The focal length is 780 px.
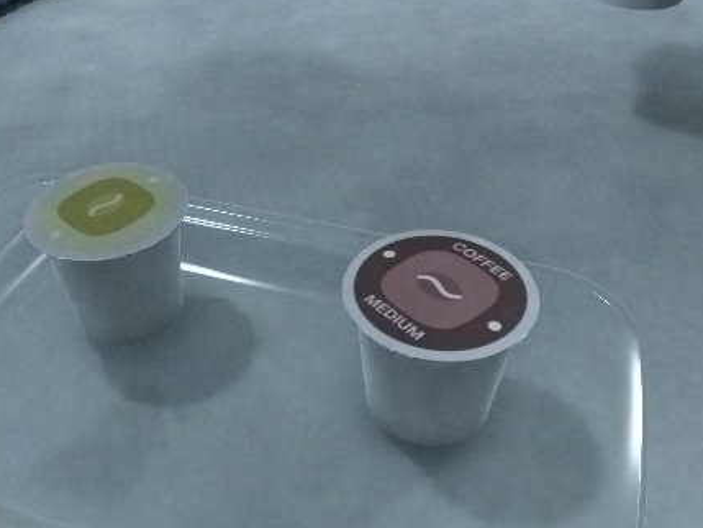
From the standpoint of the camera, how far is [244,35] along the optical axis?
43.9 centimetres

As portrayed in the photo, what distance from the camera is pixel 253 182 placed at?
0.33m

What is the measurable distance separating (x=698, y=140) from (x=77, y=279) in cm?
26.9

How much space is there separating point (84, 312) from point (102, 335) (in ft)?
0.04

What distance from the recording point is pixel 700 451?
229 mm

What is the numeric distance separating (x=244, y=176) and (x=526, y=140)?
0.13 metres

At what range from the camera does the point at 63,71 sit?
0.41 meters

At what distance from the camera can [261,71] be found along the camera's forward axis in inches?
15.96

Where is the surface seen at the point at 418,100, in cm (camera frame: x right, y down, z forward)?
(3.1, -7.9, 38.1)

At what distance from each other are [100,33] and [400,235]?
11.80 inches

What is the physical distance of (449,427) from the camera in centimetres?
21.6

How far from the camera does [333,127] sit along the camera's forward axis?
1.189ft

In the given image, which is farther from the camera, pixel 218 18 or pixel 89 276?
pixel 218 18

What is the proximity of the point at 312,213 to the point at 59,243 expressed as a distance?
4.55 inches

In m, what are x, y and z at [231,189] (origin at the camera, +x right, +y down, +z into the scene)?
(-0.051, -0.032, 0.325)

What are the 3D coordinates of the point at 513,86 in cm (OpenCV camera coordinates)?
(7.8, -8.7, 39.1)

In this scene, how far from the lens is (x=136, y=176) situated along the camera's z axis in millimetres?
246

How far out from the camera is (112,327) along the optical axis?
24.2 centimetres

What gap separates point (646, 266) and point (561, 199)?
0.151ft
